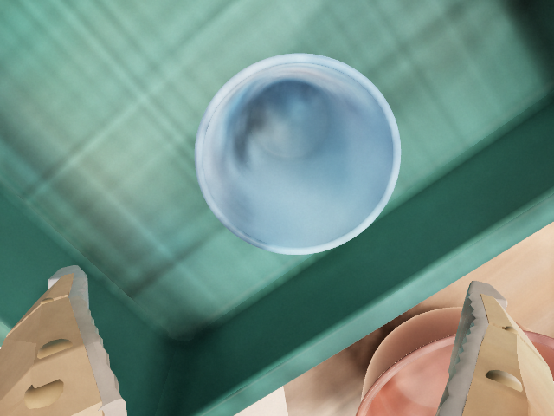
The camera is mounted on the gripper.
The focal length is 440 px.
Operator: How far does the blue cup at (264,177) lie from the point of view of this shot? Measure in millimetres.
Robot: The camera is separated from the blue cup at (264,177) by 228 millimetres.
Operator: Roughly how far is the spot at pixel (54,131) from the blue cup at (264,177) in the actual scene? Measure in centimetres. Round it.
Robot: In the real scene, the spot at pixel (54,131) and the blue cup at (264,177) are separated by 12 centimetres, point to point.
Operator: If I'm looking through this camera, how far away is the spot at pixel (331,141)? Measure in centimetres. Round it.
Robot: The spot at pixel (331,141) sits 24 centimetres from the camera.
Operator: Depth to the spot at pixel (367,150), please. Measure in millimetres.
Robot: The distance from the camera to the spot at pixel (367,150) is 195 millimetres.
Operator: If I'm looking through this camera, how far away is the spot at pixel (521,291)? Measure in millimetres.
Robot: The spot at pixel (521,291) has a depth from the camera of 294 millimetres.
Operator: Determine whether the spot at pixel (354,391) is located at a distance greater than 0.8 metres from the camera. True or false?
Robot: False.
